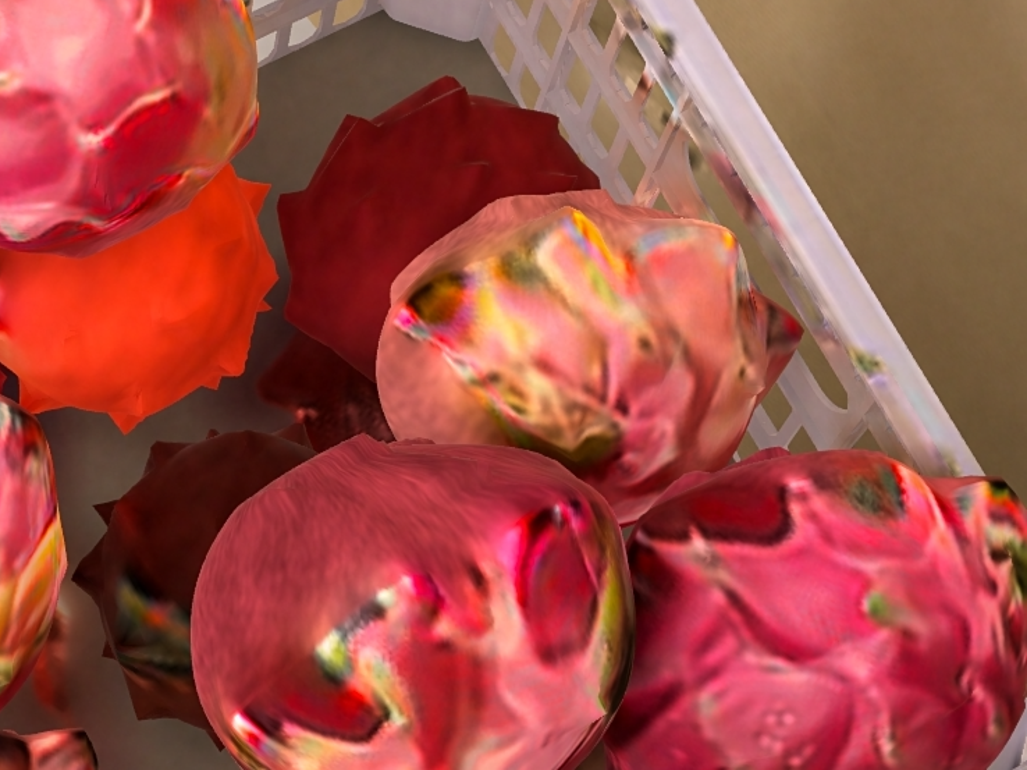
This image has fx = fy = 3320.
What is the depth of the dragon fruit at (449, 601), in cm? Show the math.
Actual size ≈ 10.7 cm
Opposite edges: (193, 601), (634, 601)
Apparent size = 634 − 193 = 441 px
Distance = focal length × actual size / apparent size = 3320 × 10.7 / 441 = 80.6 cm
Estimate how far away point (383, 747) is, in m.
0.778
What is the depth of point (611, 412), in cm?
85.7
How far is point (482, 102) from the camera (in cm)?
94.6
